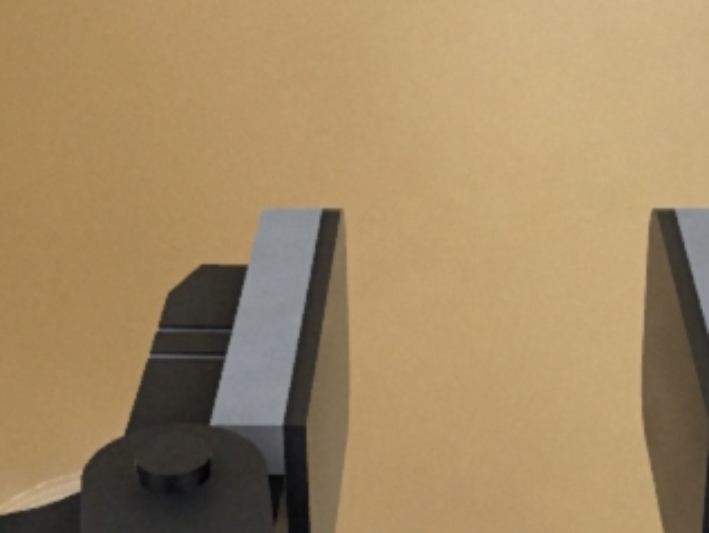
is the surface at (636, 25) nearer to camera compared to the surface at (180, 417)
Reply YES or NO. NO
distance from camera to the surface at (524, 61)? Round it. 13 in
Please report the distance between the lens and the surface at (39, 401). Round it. 14 in
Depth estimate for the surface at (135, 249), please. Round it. 13 in
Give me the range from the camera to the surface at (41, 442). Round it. 14 in
